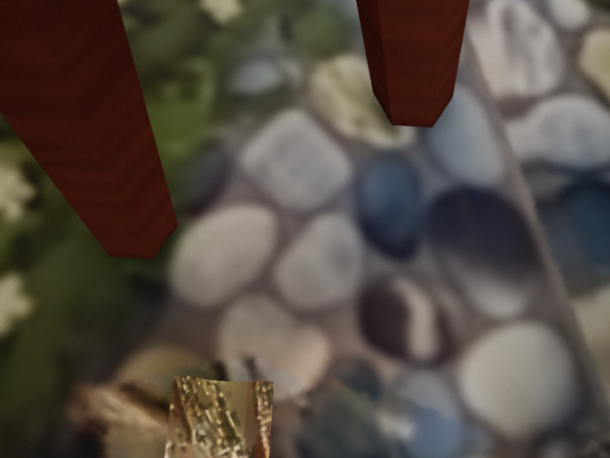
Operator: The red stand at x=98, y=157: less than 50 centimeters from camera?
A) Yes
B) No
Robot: A
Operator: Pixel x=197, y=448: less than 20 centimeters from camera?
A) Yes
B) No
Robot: B
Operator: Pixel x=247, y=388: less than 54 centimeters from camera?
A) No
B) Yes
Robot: B
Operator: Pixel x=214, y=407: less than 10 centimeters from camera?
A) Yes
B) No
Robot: B
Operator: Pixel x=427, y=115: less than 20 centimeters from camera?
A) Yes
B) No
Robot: B
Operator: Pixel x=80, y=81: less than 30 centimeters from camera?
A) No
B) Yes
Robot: B
